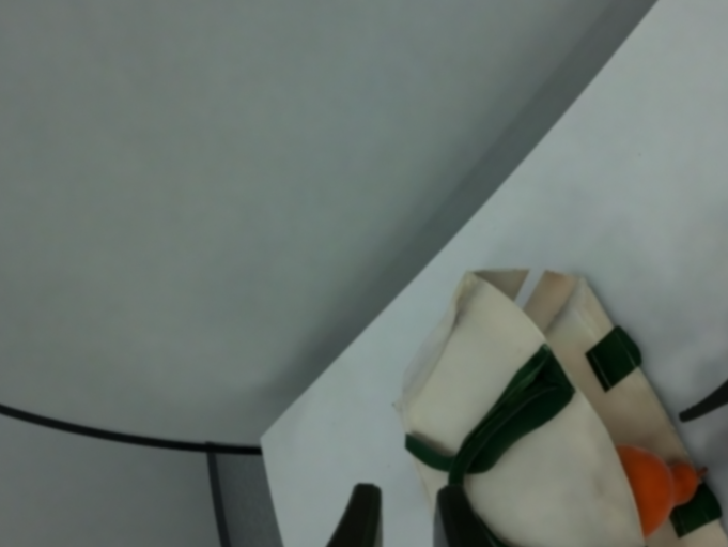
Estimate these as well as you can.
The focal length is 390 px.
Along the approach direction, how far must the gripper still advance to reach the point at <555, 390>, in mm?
129 millimeters.

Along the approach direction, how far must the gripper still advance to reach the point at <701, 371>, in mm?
136 millimeters.

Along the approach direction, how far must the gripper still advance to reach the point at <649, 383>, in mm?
163 millimeters.

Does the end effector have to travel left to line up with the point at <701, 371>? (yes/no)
No.

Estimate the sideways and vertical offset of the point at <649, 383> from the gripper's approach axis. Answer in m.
0.20 meters to the right and 0.08 meters down.

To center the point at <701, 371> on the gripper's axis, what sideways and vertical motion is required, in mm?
232 millimeters to the right and 63 millimeters down.

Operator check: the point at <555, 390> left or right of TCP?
Right.

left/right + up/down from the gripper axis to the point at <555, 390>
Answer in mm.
95 millimeters to the right and 53 millimeters down.

